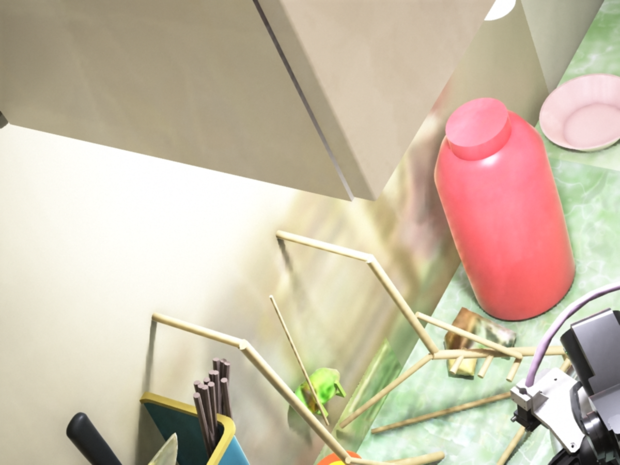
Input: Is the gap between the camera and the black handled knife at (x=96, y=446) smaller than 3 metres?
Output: yep
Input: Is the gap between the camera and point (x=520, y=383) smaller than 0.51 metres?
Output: nope
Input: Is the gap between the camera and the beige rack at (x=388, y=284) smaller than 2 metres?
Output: yep
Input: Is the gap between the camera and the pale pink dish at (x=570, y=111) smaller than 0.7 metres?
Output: nope
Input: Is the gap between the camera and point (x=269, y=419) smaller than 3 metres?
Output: yep
